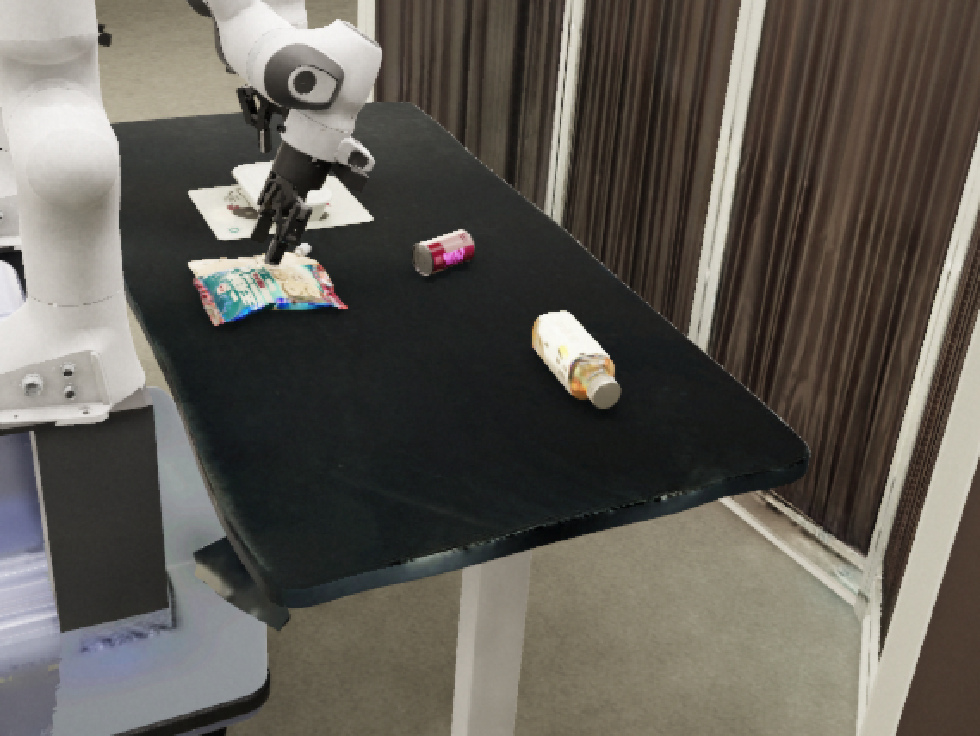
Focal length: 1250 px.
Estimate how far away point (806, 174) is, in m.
2.306
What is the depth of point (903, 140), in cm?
211.0
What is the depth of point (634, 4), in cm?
259.6
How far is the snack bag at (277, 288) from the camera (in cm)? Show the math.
True span ≈ 18.6 cm
Edge pixels: (201, 299), (330, 282)
Span in pixels = √((330 - 201)² + (299 - 282)²) = 130 px
Distance from the camera = focal length × true span / span in pixels = 1250 × 18.6 / 130 = 178.8 cm
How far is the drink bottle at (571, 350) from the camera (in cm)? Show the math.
True span ≈ 7.1 cm
Edge pixels: (550, 368), (590, 334)
Span in pixels = √((590 - 550)² + (368 - 334)²) = 52 px
Distance from the camera = focal length × true span / span in pixels = 1250 × 7.1 / 52 = 170.7 cm
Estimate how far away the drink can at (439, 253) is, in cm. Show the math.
True span ≈ 9.9 cm
Edge pixels: (413, 262), (473, 242)
Span in pixels = √((473 - 413)² + (262 - 242)²) = 63 px
Distance from the camera = focal length × true span / span in pixels = 1250 × 9.9 / 63 = 196.4 cm
